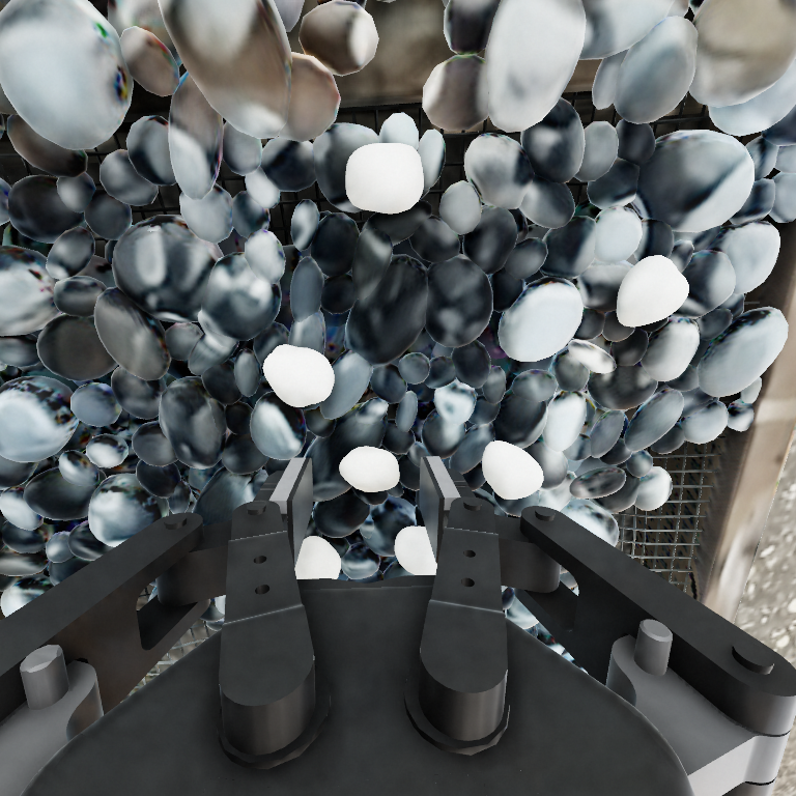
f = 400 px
[request] Exceeds 3.7cm in width: the white pebble at pixel (371,465)? (Y/N)
[reply] N
[request] Give the depth of the white pebble at pixel (371,465) relative to the camera. No need to be exact.
[reply] 15cm
